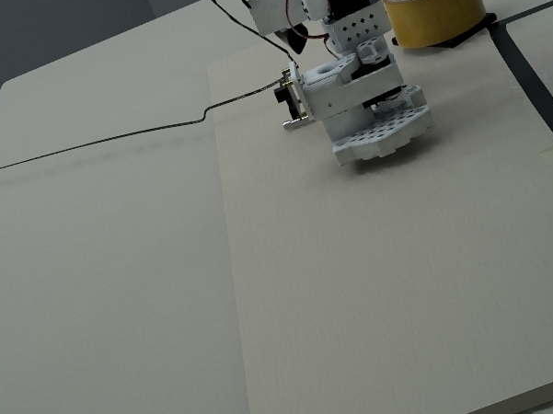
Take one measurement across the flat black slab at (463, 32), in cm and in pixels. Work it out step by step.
Physical size: about 6.5 cm
Opposite edges: (439, 47), (496, 15)
Size in pixels = sqrt((496 - 439)^2 + (47 - 15)^2) = 65 px
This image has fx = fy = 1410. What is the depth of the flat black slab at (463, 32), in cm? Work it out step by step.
Depth = focal length * physical size / size in pixels = 1410 * 6.5 / 65 = 141.0 cm
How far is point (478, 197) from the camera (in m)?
1.052
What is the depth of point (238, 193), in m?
1.259
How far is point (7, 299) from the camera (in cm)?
130.0
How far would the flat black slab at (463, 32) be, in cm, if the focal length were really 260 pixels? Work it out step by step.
Depth = focal length * physical size / size in pixels = 260 * 6.5 / 65 = 26.0 cm
